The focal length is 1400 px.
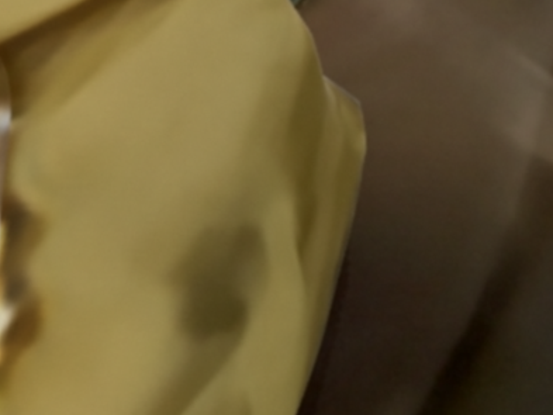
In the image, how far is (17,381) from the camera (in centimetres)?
38.6

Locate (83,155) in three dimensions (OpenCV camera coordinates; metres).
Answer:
(-0.054, -0.015, 0.390)

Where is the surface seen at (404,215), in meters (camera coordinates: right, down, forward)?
(0.049, 0.003, 0.531)

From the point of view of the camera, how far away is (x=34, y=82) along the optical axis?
15.43 inches

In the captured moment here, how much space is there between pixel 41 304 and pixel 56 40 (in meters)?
0.074

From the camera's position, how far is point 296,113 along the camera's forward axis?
41.2cm

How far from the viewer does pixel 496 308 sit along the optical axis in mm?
521

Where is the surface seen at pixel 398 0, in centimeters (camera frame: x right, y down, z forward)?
(4.9, -8.3, 55.5)

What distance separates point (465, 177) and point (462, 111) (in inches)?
1.06

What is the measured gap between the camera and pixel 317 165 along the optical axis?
0.423 m

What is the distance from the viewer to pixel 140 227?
39.2cm

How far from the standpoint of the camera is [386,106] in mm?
543

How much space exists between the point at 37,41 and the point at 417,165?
0.624 feet

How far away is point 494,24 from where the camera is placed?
0.552 meters

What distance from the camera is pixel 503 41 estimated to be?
55.0 centimetres
